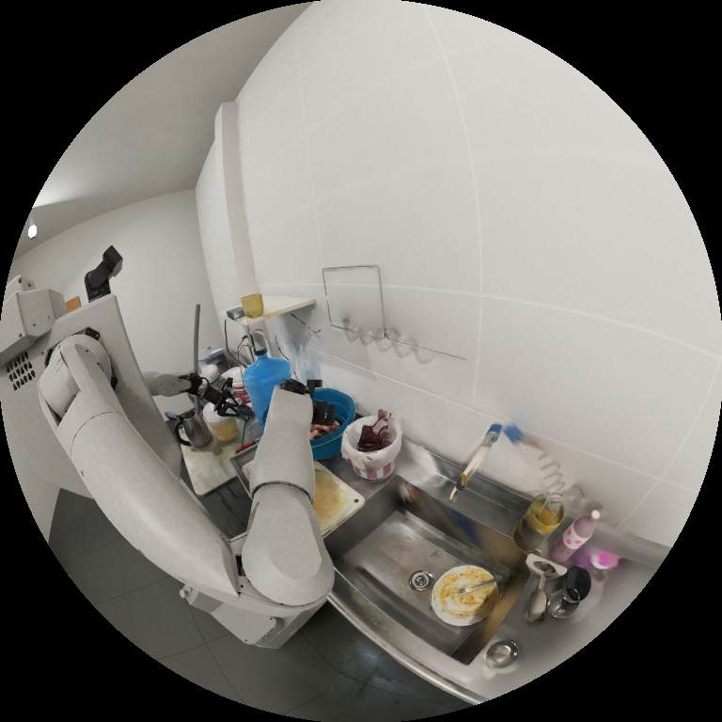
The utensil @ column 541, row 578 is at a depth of 0.36 m.
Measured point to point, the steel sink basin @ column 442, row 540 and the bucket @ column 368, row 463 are 0.49 m apart.
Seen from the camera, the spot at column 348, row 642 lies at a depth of 0.70 m.
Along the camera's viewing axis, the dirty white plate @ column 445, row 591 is 0.57 m out.
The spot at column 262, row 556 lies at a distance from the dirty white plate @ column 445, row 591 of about 0.82 m.
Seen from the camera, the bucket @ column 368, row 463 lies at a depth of 0.76 m.
